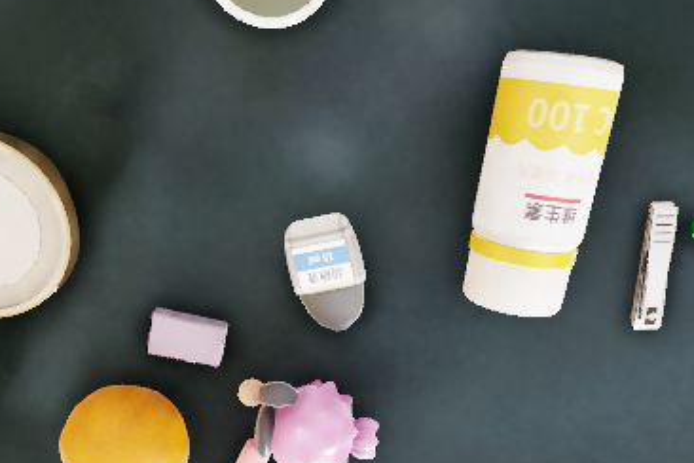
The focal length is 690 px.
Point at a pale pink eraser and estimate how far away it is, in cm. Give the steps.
Location: (209, 340)
Endpoints: (150, 329), (223, 345)
Apparent size = sqrt((223 - 150)^2 + (345 - 329)^2) = 75 px
Real size: about 3.2 cm
Depth = focal length * real size / apparent size = 690 * 3.2 / 75 = 29.4 cm
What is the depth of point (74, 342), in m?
0.30
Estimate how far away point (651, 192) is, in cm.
28.4
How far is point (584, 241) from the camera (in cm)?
29.1
